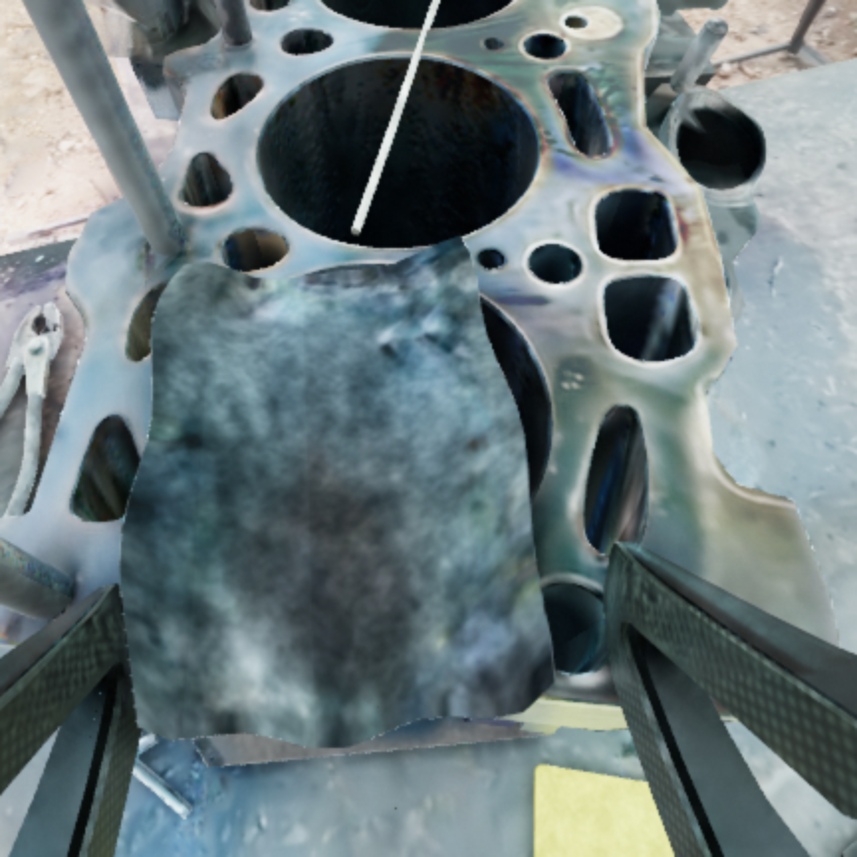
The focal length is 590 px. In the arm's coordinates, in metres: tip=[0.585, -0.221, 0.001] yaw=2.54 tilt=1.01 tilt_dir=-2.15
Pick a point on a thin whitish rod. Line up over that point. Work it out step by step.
Thin whitish rod: pixel (407, 80)
Spot straight below the gripper: (368, 603)
Gap right in the image: about 0.022 m
Gap up in the image: about 0.145 m
Image right, in the arm's axes = (cos(yaw), sin(yaw)) = (cos(2.54), sin(2.54)) = (-0.824, 0.566)
Image up, in the arm's axes = (-sin(yaw), cos(yaw)) = (-0.566, -0.824)
Move = gap right * image right + gap up * image up = 0.022 * (-0.824, 0.566) + 0.145 * (-0.566, -0.824) = (-0.100, -0.107) m
Goal = tip + move = (0.585, -0.221) + (-0.100, -0.107) = (0.485, -0.328) m
Distance to move = sqrt((-0.100)^2 + (-0.107)^2) = 0.146 m
Lined up before the move (within 0.02 m)? 0.146 >= 0.02, so no
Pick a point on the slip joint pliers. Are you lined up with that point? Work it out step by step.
Slip joint pliers: pixel (22, 352)
Spot straight below the gripper: (368, 603)
Gap right in the image: about -0.242 m
Gap up in the image: about 0.247 m
Image right, in the arm's axes = (cos(yaw), sin(yaw)) = (cos(2.54), sin(2.54)) = (-0.824, 0.566)
Image up, in the arm's axes = (-sin(yaw), cos(yaw)) = (-0.566, -0.824)
Move = gap right * image right + gap up * image up = -0.242 * (-0.824, 0.566) + 0.247 * (-0.566, -0.824) = (0.060, -0.340) m
Goal = tip + move = (0.585, -0.221) + (0.060, -0.340) = (0.645, -0.561) m
Distance to move = sqrt(0.060^2 + (-0.340)^2) = 0.345 m
Lined up (within 0.02 m)? 0.345 >= 0.02, so no
